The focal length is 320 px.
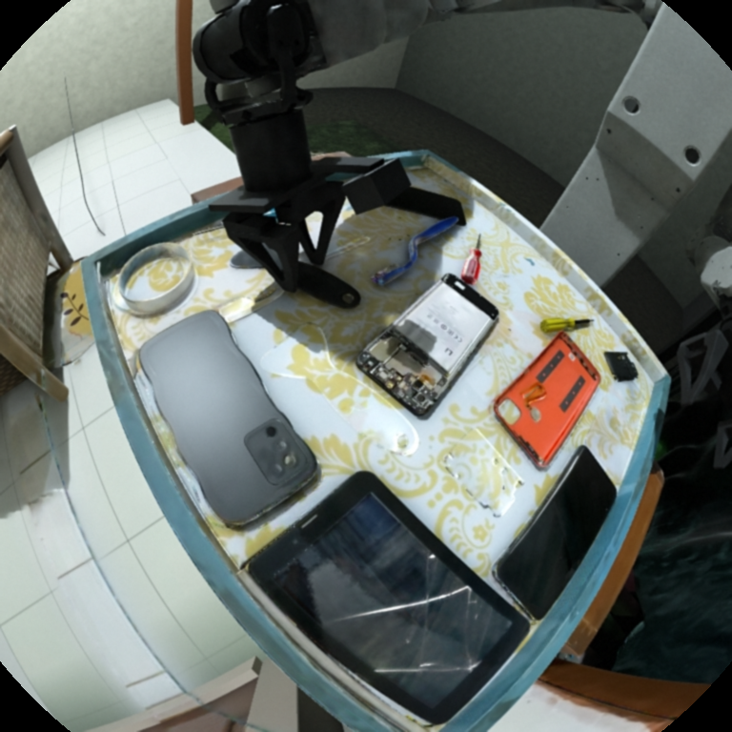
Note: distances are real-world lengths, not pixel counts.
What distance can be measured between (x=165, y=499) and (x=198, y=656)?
24.04 inches

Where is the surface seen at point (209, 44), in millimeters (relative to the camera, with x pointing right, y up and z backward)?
(-103, 211, -118)

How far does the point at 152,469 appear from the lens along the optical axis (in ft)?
0.572

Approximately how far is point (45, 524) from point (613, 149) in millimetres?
1418

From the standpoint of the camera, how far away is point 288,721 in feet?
0.665

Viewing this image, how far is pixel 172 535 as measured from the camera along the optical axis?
0.535m

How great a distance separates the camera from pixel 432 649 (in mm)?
159

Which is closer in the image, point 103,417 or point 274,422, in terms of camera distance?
point 274,422

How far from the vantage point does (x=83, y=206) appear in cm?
94.1

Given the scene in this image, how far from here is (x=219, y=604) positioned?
19.20 inches

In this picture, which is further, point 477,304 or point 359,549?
point 477,304

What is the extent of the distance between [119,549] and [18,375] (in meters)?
0.475

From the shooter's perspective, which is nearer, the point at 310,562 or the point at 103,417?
the point at 310,562

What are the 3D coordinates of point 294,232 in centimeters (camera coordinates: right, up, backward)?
(-5.2, 9.7, -21.7)

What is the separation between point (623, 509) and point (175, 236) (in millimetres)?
555

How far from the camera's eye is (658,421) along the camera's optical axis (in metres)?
0.289

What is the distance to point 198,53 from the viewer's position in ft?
0.406
